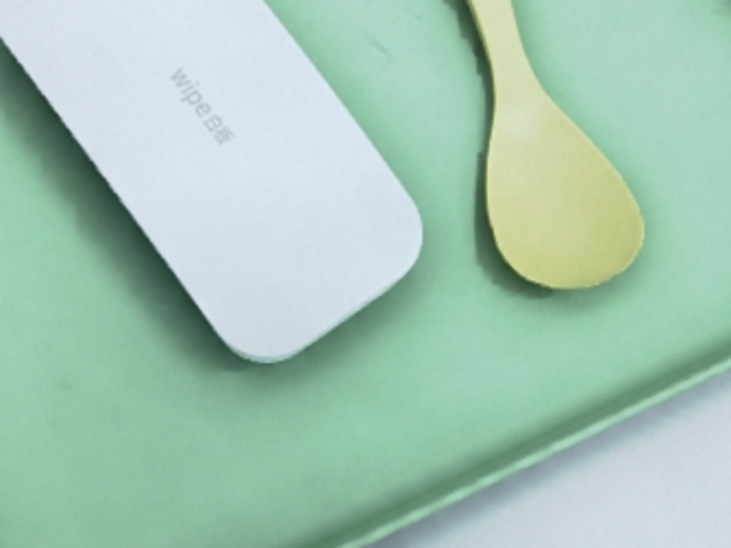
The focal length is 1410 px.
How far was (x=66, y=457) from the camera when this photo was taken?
36.1 centimetres

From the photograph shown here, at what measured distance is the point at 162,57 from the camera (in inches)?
14.22

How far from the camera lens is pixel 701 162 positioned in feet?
1.295

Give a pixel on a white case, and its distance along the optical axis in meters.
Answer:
(168, 68), 0.360 meters

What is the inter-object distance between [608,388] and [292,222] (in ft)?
0.316

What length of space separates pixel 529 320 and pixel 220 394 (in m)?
0.085

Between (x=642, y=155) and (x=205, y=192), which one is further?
(x=642, y=155)

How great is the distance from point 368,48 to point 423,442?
0.112m

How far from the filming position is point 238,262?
1.148 feet

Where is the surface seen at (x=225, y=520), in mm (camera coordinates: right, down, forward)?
(-36, 63, 359)

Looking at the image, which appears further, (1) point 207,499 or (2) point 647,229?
(2) point 647,229

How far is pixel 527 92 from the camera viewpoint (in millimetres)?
391

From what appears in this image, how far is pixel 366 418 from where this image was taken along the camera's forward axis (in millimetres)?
368

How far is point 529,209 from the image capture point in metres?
0.383

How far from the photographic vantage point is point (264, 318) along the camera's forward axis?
0.349 metres

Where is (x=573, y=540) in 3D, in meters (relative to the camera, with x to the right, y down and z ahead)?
(0.055, 0.070, 0.369)

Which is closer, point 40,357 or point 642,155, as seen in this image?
point 40,357

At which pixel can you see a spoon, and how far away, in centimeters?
(588, 240), 37.9 centimeters

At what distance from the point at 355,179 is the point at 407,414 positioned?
6.3 centimetres
